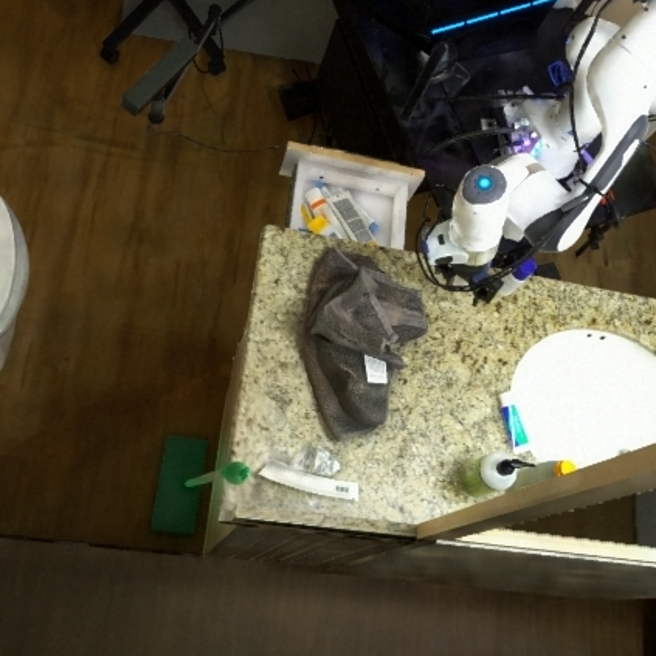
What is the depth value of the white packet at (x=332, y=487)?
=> 1.45 m or so.
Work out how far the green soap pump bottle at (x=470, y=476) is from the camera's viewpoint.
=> Its depth is about 1.46 m.
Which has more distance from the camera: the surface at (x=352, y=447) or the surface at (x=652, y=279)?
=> It would be the surface at (x=652, y=279).
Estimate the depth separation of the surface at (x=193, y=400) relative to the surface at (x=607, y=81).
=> It's 1.10 m farther away.
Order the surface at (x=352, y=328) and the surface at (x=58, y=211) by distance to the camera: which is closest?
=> It looks like the surface at (x=352, y=328) is nearer.
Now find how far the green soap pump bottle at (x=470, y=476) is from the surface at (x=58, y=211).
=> Straight line: 1.52 m.
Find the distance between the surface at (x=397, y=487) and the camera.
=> Its depth is about 1.48 m.
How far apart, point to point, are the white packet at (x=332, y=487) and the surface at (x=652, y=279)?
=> My estimate is 1.79 m.
